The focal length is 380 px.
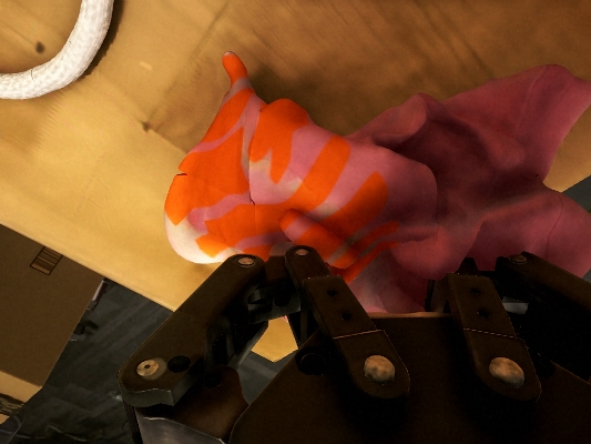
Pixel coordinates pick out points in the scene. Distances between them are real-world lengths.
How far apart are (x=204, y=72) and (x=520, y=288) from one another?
18.0 centimetres

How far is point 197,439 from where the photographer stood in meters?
0.078

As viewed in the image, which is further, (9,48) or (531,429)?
(9,48)

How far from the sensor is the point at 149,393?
0.254 ft

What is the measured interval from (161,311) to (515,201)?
5.950ft

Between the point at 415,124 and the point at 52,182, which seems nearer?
the point at 415,124

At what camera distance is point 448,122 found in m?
0.158

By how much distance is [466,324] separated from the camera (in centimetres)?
9.0

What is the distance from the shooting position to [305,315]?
107mm

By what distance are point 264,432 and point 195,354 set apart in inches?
0.96

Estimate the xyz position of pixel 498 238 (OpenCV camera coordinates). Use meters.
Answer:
(0.066, 0.005, 0.124)

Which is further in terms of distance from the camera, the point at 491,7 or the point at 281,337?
the point at 281,337

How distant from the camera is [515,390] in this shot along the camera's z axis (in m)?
0.072

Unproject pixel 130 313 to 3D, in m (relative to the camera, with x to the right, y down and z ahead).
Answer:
(-0.789, 0.436, 1.764)

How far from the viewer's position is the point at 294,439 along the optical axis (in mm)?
70

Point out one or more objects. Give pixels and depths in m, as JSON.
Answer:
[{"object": "pink orange cloth", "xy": [464, 147], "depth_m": 0.153}, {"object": "thick white rope", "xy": [49, 79], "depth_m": 0.194}]

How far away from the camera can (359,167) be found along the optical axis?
131 mm

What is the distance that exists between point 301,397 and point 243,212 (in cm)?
8.8
